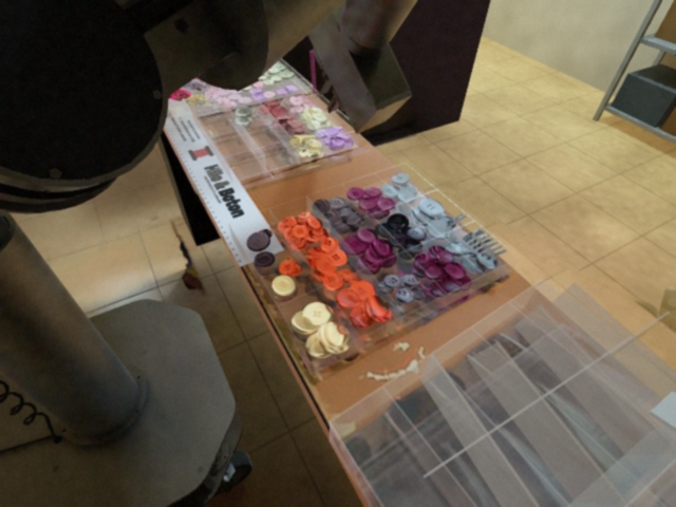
depth from camera for the clear organizer tray near x=217, y=149
Report lengths in cm.
53.8
depth from camera for the surface at x=121, y=71
Report lengths in cm.
14.3
depth from camera for the surface at x=173, y=87
Report lengths in cm.
15.6
depth from camera for the surface at x=313, y=0
Report lengths in cm.
17.6
depth from camera for the surface at x=323, y=208
Report lengths in cm.
47.2
depth from camera for the surface at x=153, y=341
Report lengths in cm.
109.3
